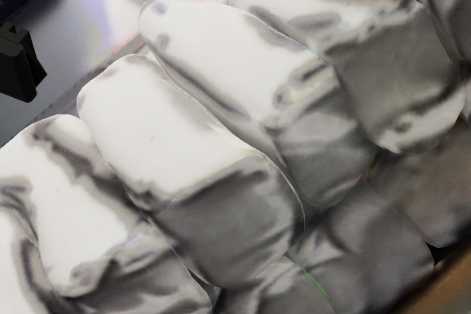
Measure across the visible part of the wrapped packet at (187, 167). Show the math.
Physical span ~ 6.3 cm
Edge pixels: (137, 208), (230, 132)
Span in pixels = sqrt((230 - 137)**2 + (208 - 132)**2) = 120 px
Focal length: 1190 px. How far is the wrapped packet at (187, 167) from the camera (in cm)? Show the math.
Distance = focal length * physical span / span in pixels = 1190 * 6.3 / 120 = 62.5 cm
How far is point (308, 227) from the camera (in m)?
0.630
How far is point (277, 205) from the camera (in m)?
0.599
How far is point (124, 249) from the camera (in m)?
0.573
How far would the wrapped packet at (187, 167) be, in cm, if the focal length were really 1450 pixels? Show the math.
Distance = focal length * physical span / span in pixels = 1450 * 6.3 / 120 = 76.1 cm
